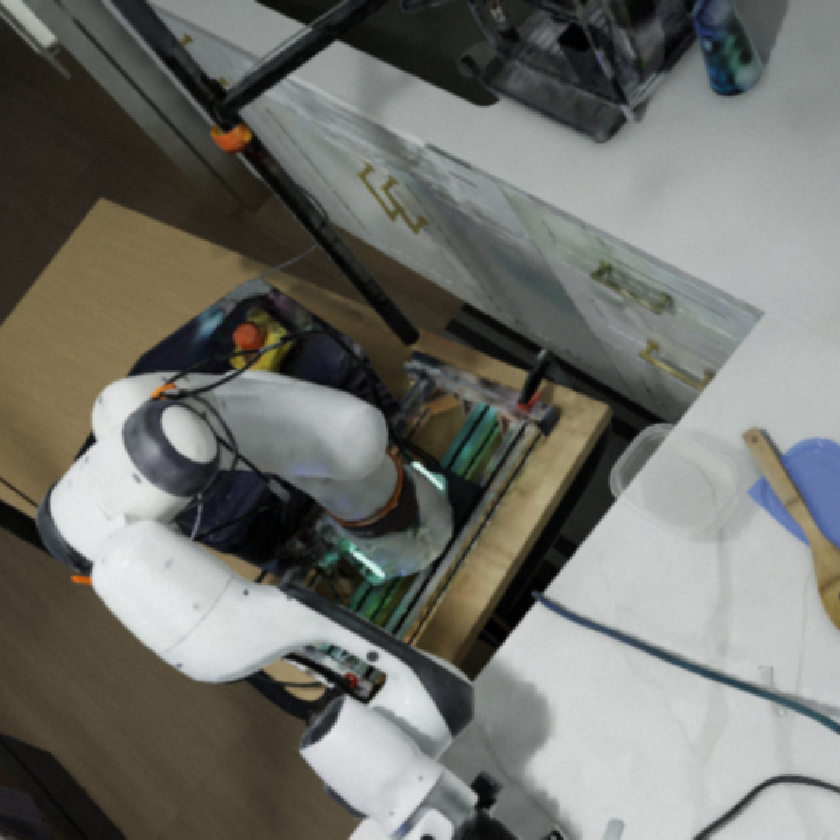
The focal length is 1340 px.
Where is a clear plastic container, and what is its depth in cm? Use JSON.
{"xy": [665, 473], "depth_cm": 169.8}
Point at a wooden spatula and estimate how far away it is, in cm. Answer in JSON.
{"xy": [833, 584], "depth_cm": 153.4}
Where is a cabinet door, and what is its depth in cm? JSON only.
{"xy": [473, 253], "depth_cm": 261.9}
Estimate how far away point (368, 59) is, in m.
2.297
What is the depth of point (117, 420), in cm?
142.2
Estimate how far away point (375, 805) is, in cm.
133.0
